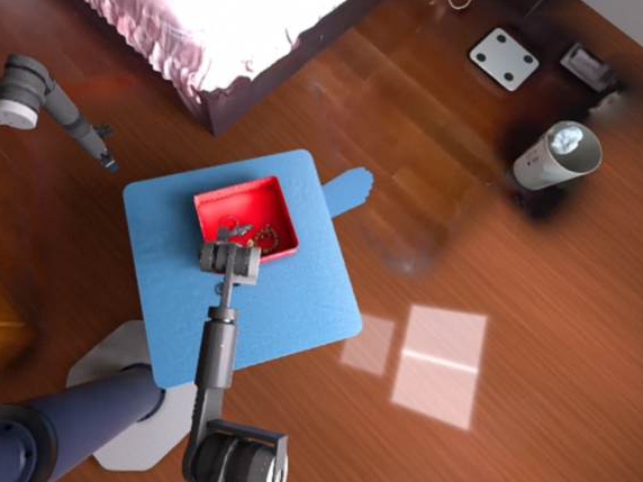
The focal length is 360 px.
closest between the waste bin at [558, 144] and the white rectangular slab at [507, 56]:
waste bin
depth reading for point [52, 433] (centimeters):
61.7
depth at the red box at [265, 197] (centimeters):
109.4
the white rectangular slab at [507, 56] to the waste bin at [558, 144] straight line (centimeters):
73.4
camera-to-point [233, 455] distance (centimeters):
50.7
